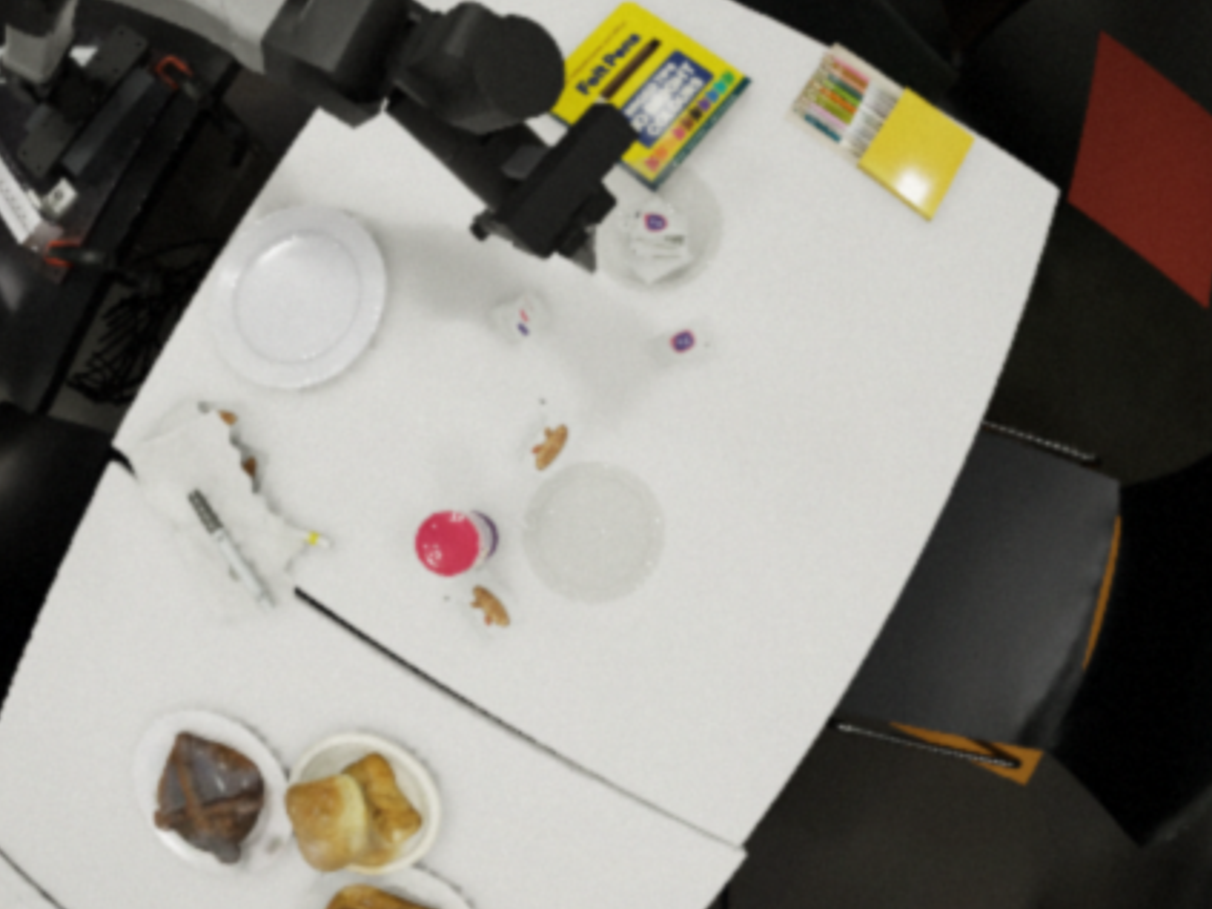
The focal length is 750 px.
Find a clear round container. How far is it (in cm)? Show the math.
Location: (574, 551)
Opposite edges: (593, 462), (593, 605)
Span in the image = 605 - 462 = 143 px
Real span: about 12.5 cm
Depth = focal length * real span / span in the image = 750 * 12.5 / 143 = 65.6 cm
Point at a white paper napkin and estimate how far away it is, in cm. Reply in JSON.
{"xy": [159, 460], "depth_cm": 69.1}
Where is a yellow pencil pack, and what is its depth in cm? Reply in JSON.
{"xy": [915, 176], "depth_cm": 65.7}
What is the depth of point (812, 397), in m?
0.646
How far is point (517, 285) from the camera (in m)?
0.700
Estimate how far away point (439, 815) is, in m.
0.609
